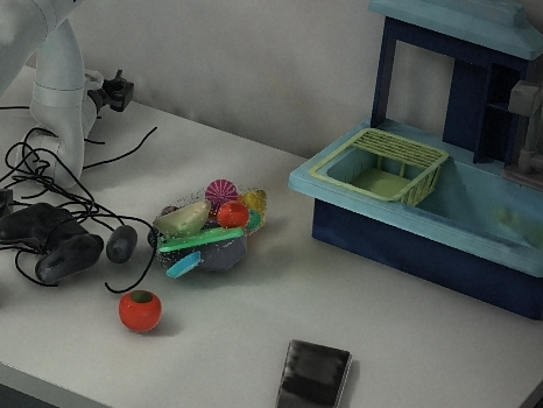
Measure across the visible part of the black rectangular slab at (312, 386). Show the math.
Actual size ~ 7.9 cm
Opposite edges: (280, 379), (342, 393)
Size in pixels = sqrt((342 - 280)**2 + (393 - 379)**2) = 64 px
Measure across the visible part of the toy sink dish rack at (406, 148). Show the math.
Actual size ~ 15.9 cm
Opposite edges: (334, 150), (436, 182)
Size in pixels = sqrt((436 - 334)**2 + (182 - 150)**2) = 107 px
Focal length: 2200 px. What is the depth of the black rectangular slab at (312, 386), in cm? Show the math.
Distance from the camera = focal length * actual size / size in pixels = 2200 * 7.9 / 64 = 271.6 cm
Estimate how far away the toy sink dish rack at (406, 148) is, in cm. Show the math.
Distance from the camera = focal length * actual size / size in pixels = 2200 * 15.9 / 107 = 326.9 cm
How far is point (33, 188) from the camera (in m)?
3.221
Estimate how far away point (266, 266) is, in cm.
306.5
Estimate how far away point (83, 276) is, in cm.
300.4
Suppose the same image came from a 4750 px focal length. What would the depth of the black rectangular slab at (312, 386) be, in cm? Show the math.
Distance from the camera = focal length * actual size / size in pixels = 4750 * 7.9 / 64 = 586.3 cm
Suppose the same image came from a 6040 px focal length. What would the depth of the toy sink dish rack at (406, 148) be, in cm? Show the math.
Distance from the camera = focal length * actual size / size in pixels = 6040 * 15.9 / 107 = 897.5 cm
